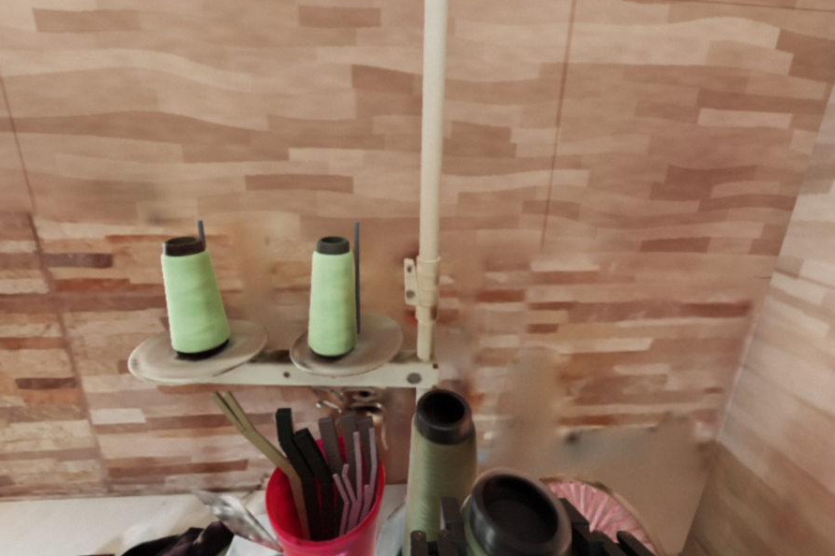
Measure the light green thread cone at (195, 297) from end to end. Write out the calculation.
Physical span: about 11.9 cm
Edge pixels: (188, 236), (203, 356)
Span in pixels = sqrt((203 - 188)^2 + (356 - 236)^2) = 121 px
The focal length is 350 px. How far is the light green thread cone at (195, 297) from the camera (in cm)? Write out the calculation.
Depth = focal length * physical span / span in pixels = 350 * 11.9 / 121 = 34.4 cm
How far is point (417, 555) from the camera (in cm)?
12.1
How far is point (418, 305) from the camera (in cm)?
34.3
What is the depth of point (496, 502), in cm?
15.5
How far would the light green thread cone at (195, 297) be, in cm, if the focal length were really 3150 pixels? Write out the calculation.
Depth = focal length * physical span / span in pixels = 3150 * 11.9 / 121 = 309.8 cm
